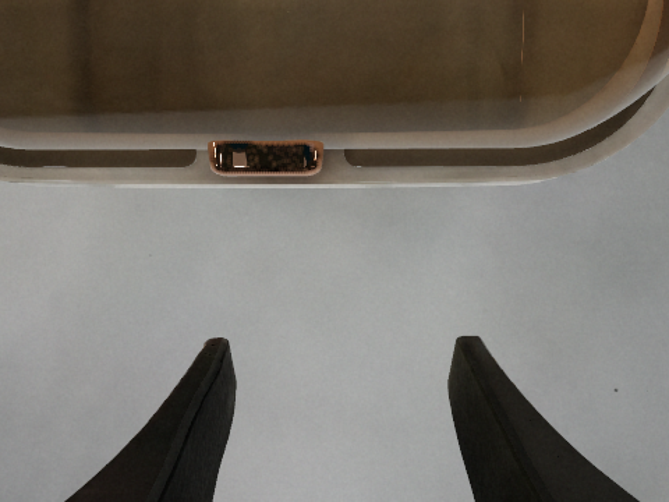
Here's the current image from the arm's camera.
The camera sees the point at (503, 357) at a depth of 326 millimetres.
The point at (38, 413) appears at a camera distance of 338 millimetres.
Measured from the camera, the point at (56, 361) is 335 millimetres away.
From where the picture was taken, the point at (468, 420) is about 116 millimetres away.
A straight line from the point at (78, 285) to the point at (38, 413) would be 104 millimetres long.
From the lens, the point at (137, 360) is about 333 millimetres away.
The 3D distance between the point at (56, 361) and the point at (468, 420) comes to 329 millimetres.
Of the point at (225, 441) and the point at (78, 285), the camera is farther from the point at (78, 285).
